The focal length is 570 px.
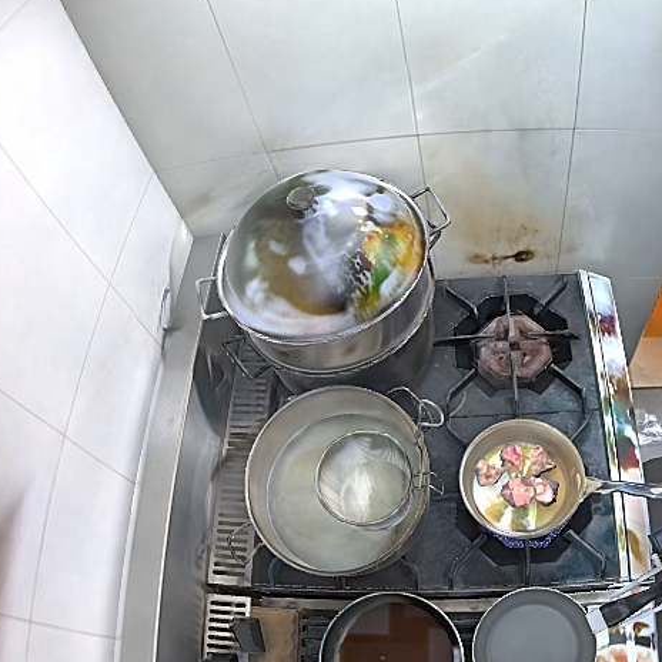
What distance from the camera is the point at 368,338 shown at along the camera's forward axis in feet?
2.69

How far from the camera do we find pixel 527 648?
700 millimetres

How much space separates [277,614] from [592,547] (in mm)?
522

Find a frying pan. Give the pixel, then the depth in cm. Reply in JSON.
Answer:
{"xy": [537, 645], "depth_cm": 69.8}

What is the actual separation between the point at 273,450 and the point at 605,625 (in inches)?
22.98

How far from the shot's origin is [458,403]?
99.0 cm

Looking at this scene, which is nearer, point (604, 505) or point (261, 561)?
point (604, 505)

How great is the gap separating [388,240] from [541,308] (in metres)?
0.43

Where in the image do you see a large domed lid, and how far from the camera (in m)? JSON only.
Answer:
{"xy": [283, 264], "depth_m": 0.764}

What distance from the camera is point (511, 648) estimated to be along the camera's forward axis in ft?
2.31

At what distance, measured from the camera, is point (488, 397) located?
982 mm

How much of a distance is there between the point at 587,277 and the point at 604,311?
3.17 inches

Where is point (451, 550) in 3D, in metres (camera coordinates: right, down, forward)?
(0.190, 0.354, 0.857)

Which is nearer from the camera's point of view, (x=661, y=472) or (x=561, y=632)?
(x=561, y=632)

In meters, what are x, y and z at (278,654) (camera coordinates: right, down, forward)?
(-0.098, 0.515, 0.813)

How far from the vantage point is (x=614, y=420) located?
90.3 cm

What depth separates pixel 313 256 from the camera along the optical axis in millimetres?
755

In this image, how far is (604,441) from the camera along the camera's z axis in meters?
0.89

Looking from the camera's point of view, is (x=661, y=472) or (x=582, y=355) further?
(x=661, y=472)
